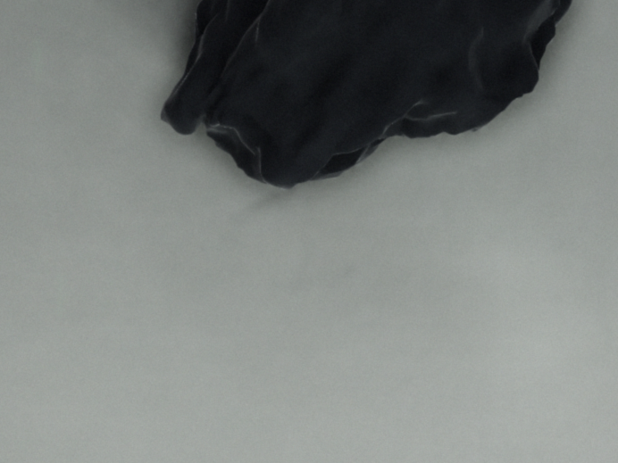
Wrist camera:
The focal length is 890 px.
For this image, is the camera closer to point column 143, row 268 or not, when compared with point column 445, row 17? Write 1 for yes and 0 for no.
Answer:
0
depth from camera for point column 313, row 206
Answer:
153 millimetres.
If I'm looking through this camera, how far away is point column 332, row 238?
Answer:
155 millimetres.
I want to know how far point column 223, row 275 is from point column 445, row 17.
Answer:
64 millimetres.
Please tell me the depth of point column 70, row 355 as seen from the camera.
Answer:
166 millimetres.
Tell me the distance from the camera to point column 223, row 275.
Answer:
158 millimetres.
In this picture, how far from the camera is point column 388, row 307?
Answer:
159 millimetres.
